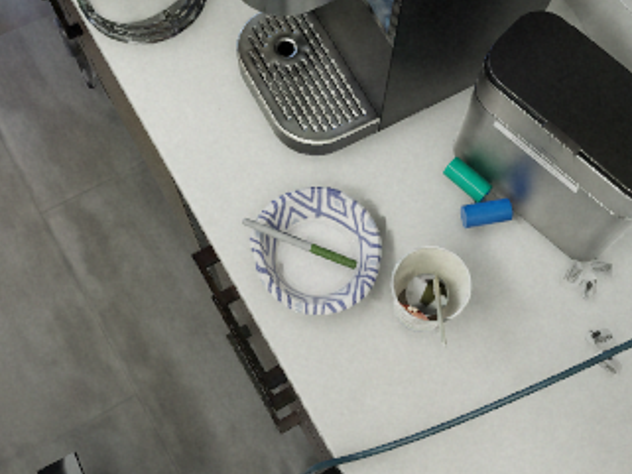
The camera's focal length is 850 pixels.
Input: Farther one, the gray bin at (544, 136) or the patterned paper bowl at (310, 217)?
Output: The patterned paper bowl, it's more distant.
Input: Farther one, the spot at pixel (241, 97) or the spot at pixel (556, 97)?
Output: The spot at pixel (241, 97), it's more distant.
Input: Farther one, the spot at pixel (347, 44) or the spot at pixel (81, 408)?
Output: The spot at pixel (81, 408), it's more distant.
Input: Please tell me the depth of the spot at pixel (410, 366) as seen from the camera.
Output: 1013 mm.
